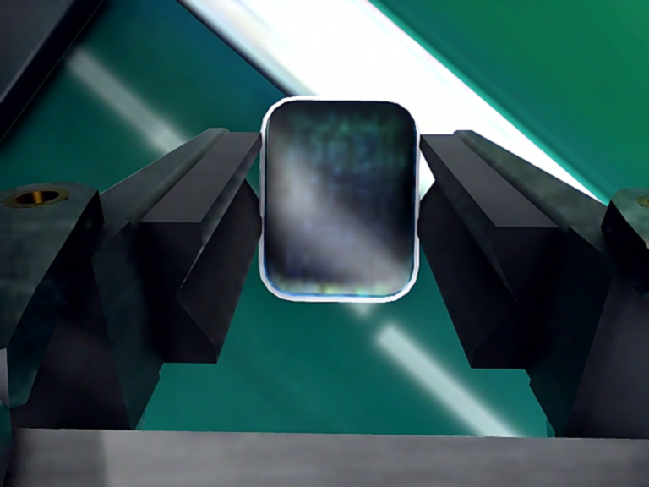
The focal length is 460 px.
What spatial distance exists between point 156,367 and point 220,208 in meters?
0.023

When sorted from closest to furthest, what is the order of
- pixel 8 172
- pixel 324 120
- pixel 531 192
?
pixel 531 192 → pixel 324 120 → pixel 8 172

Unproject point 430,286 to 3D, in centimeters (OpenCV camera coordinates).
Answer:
(3.8, 1.5, 16.3)

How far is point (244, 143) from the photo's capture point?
9.4cm

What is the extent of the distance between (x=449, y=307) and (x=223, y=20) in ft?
0.445

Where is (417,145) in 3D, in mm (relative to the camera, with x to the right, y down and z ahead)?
(21, -22, 106)

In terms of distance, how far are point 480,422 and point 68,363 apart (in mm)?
149

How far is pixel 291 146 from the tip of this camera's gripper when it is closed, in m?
0.014

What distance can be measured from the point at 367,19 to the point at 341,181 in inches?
3.41

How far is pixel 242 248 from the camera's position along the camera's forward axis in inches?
3.46

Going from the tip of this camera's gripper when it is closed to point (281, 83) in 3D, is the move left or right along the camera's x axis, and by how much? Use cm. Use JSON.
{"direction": "left", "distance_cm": 1.9}

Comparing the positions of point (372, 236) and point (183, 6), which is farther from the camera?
point (183, 6)

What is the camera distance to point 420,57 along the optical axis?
163 millimetres

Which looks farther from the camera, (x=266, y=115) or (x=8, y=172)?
(x=8, y=172)

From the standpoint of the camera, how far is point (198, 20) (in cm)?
16.3

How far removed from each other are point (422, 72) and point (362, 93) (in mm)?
23

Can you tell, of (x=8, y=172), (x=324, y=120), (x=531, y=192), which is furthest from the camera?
(x=8, y=172)

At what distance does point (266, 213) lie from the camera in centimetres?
10.6

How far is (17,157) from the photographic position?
16.2 cm

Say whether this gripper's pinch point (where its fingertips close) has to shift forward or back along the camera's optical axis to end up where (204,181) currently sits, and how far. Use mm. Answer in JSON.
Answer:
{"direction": "back", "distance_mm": 38}

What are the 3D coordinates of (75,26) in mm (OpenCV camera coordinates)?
(-84, -73, 155)

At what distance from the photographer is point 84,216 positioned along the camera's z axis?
0.044 metres

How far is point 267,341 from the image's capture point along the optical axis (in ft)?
0.533

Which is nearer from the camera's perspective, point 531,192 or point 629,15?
point 531,192

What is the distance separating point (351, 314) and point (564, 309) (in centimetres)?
11.2

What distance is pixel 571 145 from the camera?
166mm

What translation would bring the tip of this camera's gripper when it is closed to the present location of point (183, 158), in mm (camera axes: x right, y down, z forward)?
(-28, 1, -29)
